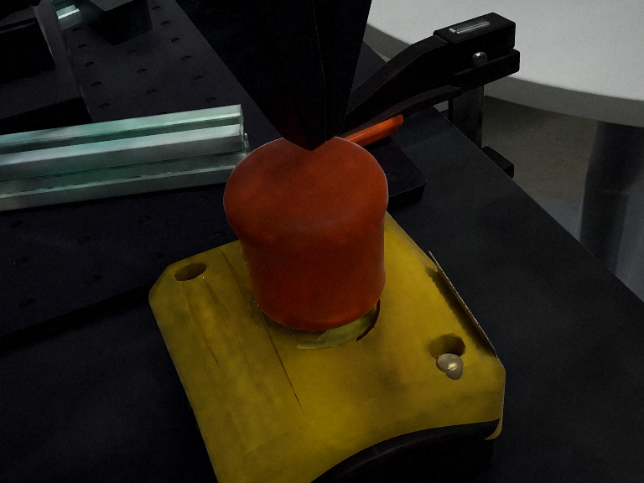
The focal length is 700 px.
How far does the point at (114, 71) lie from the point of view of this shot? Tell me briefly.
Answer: The depth is 38.8 centimetres.
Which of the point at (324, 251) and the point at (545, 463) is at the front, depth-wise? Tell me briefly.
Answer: the point at (324, 251)
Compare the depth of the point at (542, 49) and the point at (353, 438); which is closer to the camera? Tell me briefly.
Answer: The point at (353, 438).
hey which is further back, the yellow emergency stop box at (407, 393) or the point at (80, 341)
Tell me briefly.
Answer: It would be the point at (80, 341).
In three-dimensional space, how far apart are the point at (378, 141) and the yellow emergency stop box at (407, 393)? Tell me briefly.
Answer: Close to 16.9 centimetres.
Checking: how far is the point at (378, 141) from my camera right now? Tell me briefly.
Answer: The point at (378, 141) sits about 31.4 centimetres away.
